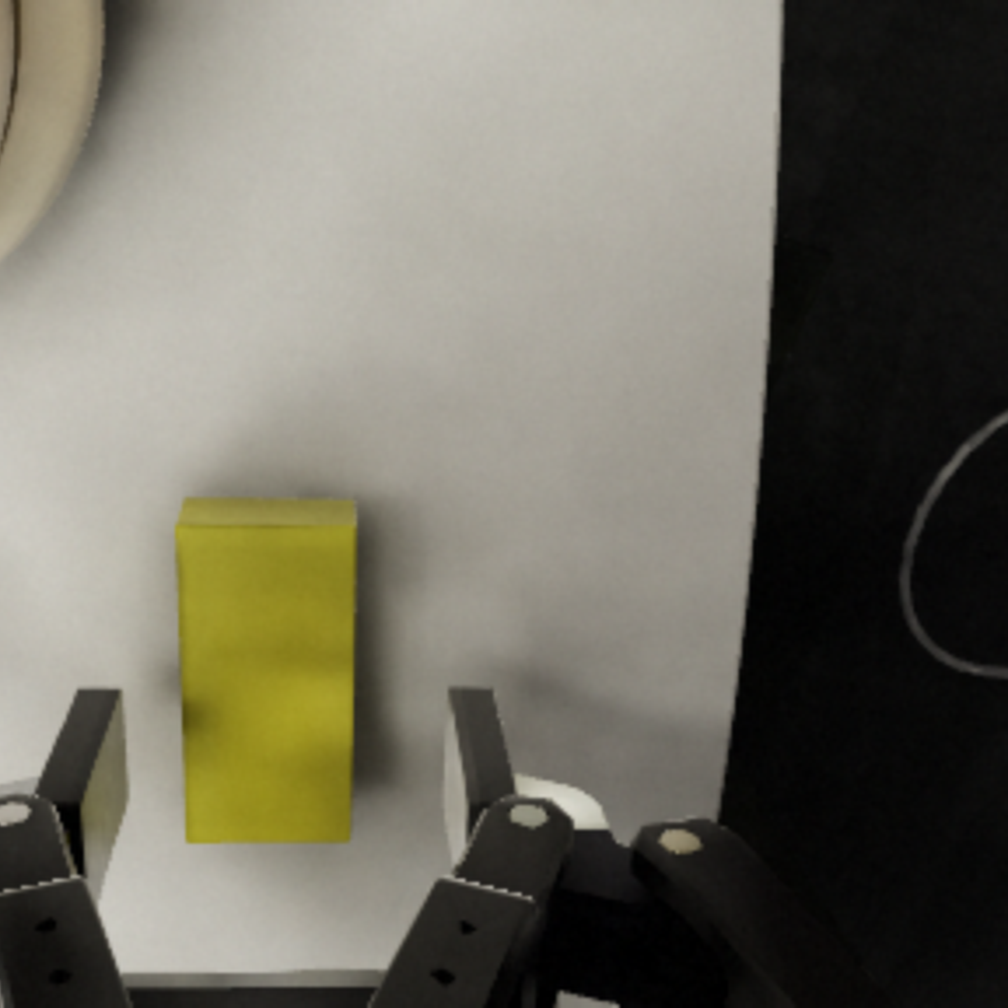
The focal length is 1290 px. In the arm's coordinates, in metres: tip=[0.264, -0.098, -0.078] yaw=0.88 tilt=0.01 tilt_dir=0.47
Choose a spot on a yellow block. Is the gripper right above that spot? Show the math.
Yellow block: pixel (264, 733)
Going straight down, the gripper lands at: (287, 718)
Gap right in the picture ≈ -0.004 m
Gap up in the picture ≈ -0.003 m
Picture right, in the arm's axes = (cos(yaw), sin(yaw)) = (cos(0.88), sin(0.88)) = (0.637, 0.771)
Picture up, in the arm's axes = (-sin(yaw), cos(yaw)) = (-0.771, 0.637)
Move = gap right · picture right + gap up · picture up = -0.004 · (0.637, 0.771) + (-0.003) · (-0.771, 0.637) = (0.000, -0.005) m
Goal = tip + move = (0.264, -0.098) + (0.000, -0.005) = (0.264, -0.103) m
Distance to move = √(0.000² + (-0.005)²) = 0.005 m
Lined up (within 0.02 m)? 0.005 < 0.02, so yes
